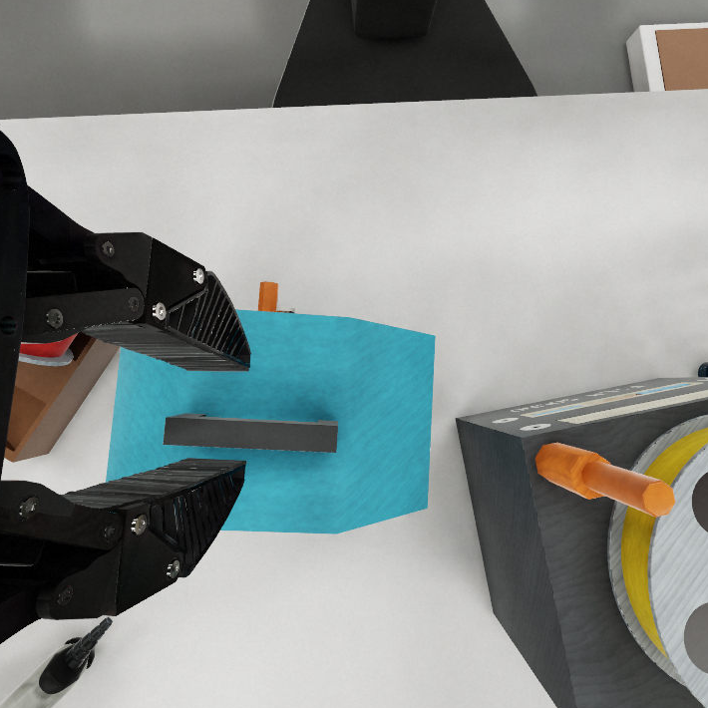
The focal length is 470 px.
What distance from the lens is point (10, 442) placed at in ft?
1.297

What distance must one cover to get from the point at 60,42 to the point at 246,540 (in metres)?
1.417

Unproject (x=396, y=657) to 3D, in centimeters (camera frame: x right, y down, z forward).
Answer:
(4.0, 27.1, 42.9)

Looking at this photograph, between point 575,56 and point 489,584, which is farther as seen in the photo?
point 575,56

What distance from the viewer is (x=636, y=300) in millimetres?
456

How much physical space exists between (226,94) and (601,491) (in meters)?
1.335

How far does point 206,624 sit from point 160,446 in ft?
0.846

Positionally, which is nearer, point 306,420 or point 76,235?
point 76,235

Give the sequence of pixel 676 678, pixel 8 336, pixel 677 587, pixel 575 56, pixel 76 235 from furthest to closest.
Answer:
pixel 575 56, pixel 676 678, pixel 677 587, pixel 76 235, pixel 8 336

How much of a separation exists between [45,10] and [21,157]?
1.164m

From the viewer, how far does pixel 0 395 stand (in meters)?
0.072

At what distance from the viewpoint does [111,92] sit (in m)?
1.225

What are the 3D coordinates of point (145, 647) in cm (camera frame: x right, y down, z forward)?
(-17.7, 25.2, 42.4)

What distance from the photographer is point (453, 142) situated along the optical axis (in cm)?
46.1

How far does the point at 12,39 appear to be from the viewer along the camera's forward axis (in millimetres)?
1227

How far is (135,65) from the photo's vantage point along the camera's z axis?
123.1 cm

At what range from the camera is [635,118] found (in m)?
0.468

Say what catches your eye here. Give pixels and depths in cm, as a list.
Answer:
- player (555, 593): 27.7 cm
- white rectangular slab (645, 77): 120.7 cm
- pin (637, 493): 19.1 cm
